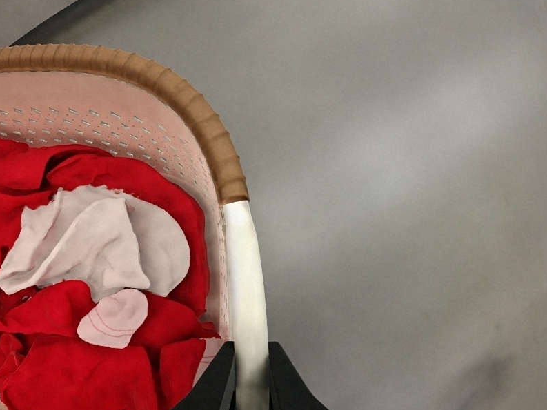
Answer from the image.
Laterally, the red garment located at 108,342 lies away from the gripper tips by eight centimetres left.
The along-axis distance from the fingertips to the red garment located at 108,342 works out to five centimetres.
